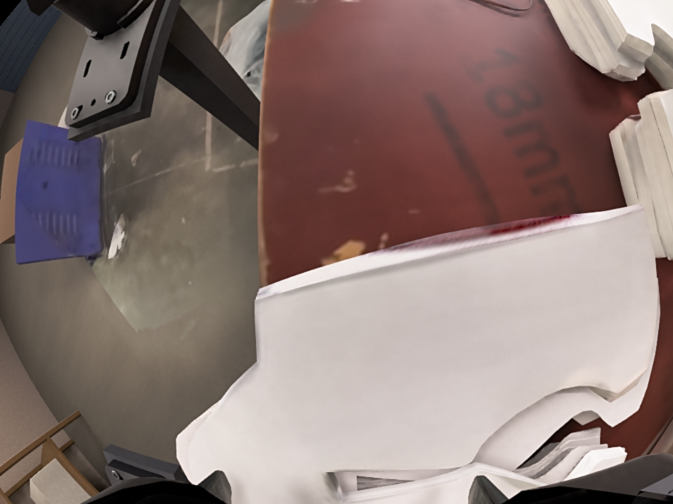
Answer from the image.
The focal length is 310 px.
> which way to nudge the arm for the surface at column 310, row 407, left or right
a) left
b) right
a
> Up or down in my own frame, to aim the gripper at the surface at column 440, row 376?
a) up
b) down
a
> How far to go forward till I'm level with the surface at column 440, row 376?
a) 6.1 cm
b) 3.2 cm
b
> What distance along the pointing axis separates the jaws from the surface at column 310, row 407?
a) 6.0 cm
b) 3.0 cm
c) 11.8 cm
b
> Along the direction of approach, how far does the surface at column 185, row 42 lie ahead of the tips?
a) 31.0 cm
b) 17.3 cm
b
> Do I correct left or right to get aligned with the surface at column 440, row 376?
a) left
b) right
b
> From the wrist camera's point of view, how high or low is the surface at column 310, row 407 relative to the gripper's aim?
up by 1.9 cm
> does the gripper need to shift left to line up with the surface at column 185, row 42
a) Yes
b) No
a
